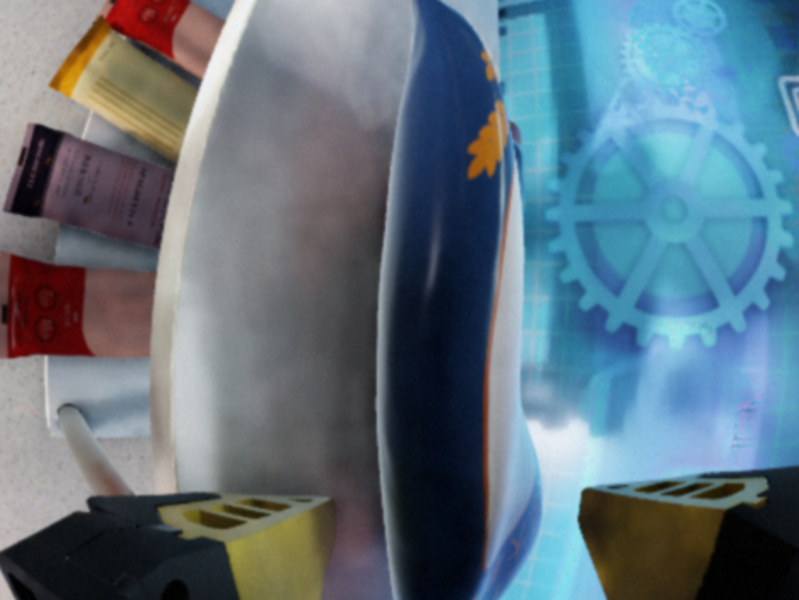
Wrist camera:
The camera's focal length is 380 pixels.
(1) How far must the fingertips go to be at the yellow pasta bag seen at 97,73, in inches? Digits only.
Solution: 15.0
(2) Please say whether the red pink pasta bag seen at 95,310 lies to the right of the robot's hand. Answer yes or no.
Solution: No.
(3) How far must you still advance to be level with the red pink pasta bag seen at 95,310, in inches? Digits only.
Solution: 5.0
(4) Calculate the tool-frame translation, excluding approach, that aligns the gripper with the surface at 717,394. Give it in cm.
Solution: 27.6 right, 4.6 down
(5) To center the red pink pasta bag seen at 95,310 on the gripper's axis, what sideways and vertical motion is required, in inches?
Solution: 10.6 left, 1.6 up
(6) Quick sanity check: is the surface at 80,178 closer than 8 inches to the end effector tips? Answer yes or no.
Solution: No.
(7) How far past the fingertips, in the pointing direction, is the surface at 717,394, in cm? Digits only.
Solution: 20.2
